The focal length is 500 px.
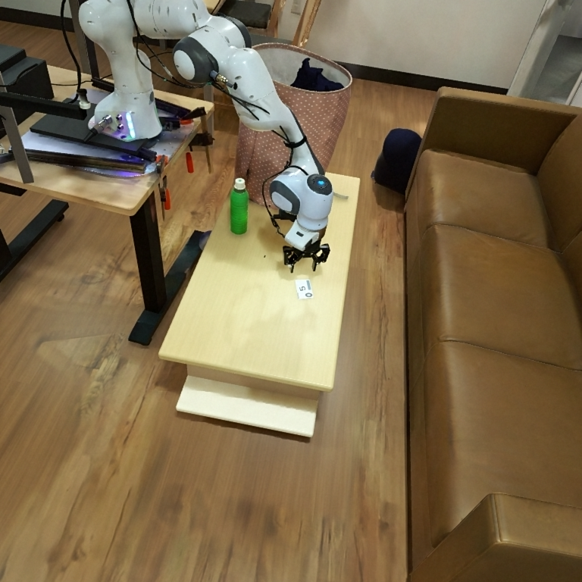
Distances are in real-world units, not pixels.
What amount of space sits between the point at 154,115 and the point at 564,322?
148.5 cm

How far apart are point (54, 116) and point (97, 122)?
15.4 centimetres

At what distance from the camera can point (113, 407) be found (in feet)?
5.816

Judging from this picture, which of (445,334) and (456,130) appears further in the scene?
(456,130)

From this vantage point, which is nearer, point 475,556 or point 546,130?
point 475,556

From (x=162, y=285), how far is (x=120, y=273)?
390mm

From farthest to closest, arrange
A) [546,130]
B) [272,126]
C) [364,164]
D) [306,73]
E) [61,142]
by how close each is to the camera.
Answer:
[364,164]
[546,130]
[306,73]
[61,142]
[272,126]

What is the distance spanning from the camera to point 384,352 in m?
2.058

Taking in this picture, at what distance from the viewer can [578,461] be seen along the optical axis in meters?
1.305

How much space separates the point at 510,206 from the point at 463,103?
51.1 cm

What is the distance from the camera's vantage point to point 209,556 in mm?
1475

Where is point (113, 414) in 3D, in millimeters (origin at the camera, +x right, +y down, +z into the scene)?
(-619, 429, 1755)

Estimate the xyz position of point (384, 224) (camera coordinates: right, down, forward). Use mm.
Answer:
(491, -348, 2641)

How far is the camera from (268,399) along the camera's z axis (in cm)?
170.9

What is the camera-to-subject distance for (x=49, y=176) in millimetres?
1451

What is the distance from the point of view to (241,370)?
1.406 metres

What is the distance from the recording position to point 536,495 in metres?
1.222
